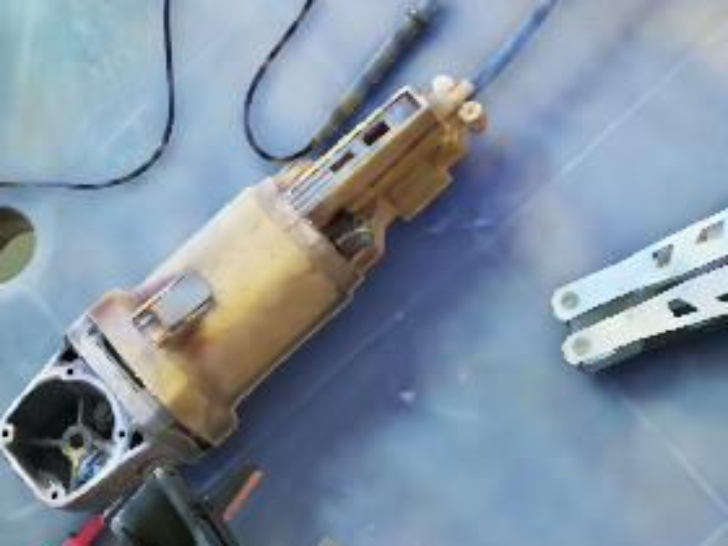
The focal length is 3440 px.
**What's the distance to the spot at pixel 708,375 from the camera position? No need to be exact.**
154cm

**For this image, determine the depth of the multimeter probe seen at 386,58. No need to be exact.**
164cm

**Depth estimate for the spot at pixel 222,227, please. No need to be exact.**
157cm

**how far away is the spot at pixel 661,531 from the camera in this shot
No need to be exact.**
153cm

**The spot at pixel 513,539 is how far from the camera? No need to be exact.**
155cm

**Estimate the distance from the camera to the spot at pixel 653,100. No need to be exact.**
159cm

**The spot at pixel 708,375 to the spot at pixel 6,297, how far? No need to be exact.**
36cm

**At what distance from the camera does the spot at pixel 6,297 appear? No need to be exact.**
168cm

